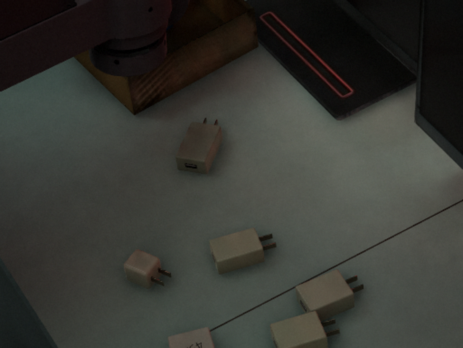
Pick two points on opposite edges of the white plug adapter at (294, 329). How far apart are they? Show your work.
Physical size ≈ 6.4 cm
Edges: (270, 329), (339, 329)
Size in the image = 339 - 270 = 69 px
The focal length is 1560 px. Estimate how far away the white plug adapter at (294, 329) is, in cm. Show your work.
Depth = focal length × physical size / size in the image = 1560 × 6.4 / 69 = 144.7 cm
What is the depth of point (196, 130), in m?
1.655
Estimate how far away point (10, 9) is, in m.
1.208
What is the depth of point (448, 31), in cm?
138.6
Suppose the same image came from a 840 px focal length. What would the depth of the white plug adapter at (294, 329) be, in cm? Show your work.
Depth = focal length × physical size / size in the image = 840 × 6.4 / 69 = 77.9 cm
